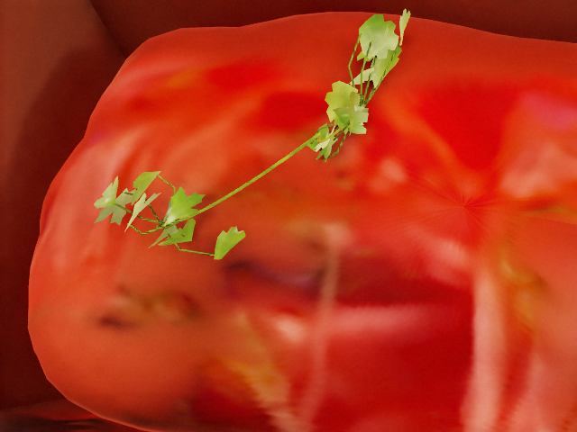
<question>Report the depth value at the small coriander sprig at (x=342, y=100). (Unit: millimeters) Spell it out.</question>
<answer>three hundred ninety-two millimetres</answer>
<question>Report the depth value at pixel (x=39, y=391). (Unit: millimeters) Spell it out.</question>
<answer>six hundred forty-nine millimetres</answer>
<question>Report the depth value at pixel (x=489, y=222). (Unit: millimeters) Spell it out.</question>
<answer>four hundred millimetres</answer>
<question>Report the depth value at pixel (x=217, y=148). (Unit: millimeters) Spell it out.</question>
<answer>four hundred twenty-one millimetres</answer>
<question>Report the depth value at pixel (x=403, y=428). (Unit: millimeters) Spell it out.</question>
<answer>four hundred thirty-three millimetres</answer>
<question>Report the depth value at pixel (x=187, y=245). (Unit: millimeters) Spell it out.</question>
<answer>four hundred fourteen millimetres</answer>
